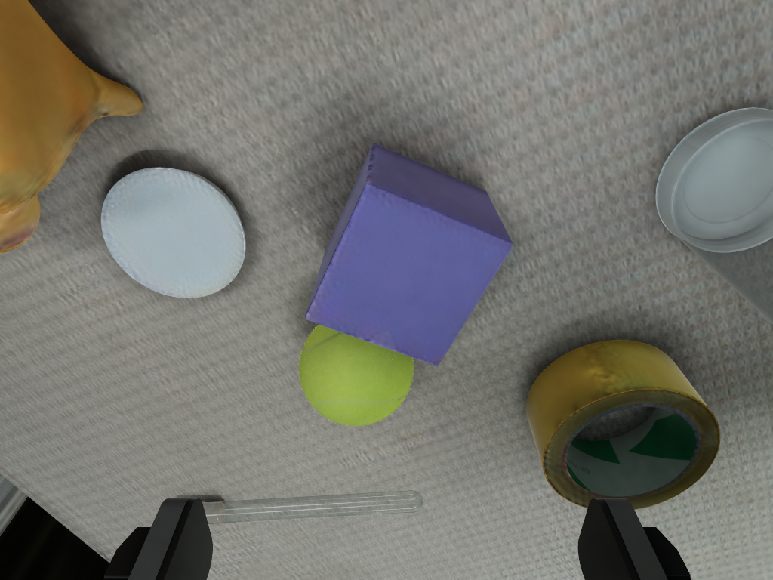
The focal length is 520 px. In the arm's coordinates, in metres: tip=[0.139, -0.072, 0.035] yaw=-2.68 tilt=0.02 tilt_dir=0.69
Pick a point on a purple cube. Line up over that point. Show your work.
Purple cube: at (438, 229)
Where the gripper would land: (396, 268)
Gap right in the image ≈ 0.017 m
Gap up in the image ≈ 0.018 m
Image right, in the arm's axes = (cos(yaw), sin(yaw)) = (cos(-2.68), sin(-2.68)) = (-0.895, -0.445)
Image up, in the arm's axes = (-sin(yaw), cos(yaw)) = (0.445, -0.895)
Move = gap right × image right + gap up × image up = 0.017 × (-0.895, -0.445) + 0.018 × (0.445, -0.895) = (-0.007, -0.024) m
New position = tip + move = (0.139, -0.072) + (-0.007, -0.024) = (0.132, -0.096) m
Length of the move = √((-0.007)² + (-0.024)²) = 0.025 m
Lined up already (within 0.02 m)? 0.025 ≥ 0.02, so no
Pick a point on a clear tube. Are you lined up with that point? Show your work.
Clear tube: at (351, 504)
Where the gripper would land: (396, 268)
Gap right in the image ≈ -0.031 m
Gap up in the image ≈ -0.233 m
Image right, in the arm's axes = (cos(yaw), sin(yaw)) = (cos(-2.68), sin(-2.68)) = (-0.895, -0.445)
Image up, in the arm's axes = (-sin(yaw), cos(yaw)) = (0.445, -0.895)
Move = gap right × image right + gap up × image up = -0.031 × (-0.895, -0.445) + (-0.233) × (0.445, -0.895) = (-0.076, 0.222) m
New position = tip + move = (0.139, -0.072) + (-0.076, 0.222) = (0.063, 0.150) m
Length of the move = √((-0.076)² + 0.222²) = 0.235 m
Lined up (within 0.02 m)? 0.235 ≥ 0.02, so no
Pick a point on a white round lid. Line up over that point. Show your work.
White round lid: at (179, 242)
Where the gripper would land: (396, 268)
Gap right in the image ≈ -0.118 m
Gap up in the image ≈ -0.016 m, after correcting for the viewing angle (in raw pixels, the point is above the landing spot)
Image right, in the arm's axes = (cos(yaw), sin(yaw)) = (cos(-2.68), sin(-2.68)) = (-0.895, -0.445)
Image up, in the arm's axes = (-sin(yaw), cos(yaw)) = (0.445, -0.895)
Move = gap right × image right + gap up × image up = -0.118 × (-0.895, -0.445) + (-0.016) × (0.445, -0.895) = (0.098, 0.067) m
New position = tip + move = (0.139, -0.072) + (0.098, 0.067) = (0.237, -0.005) m
Length of the move = √(0.098² + 0.067²) = 0.119 m
Lined up already (within 0.02 m)? 0.119 ≥ 0.02, so no
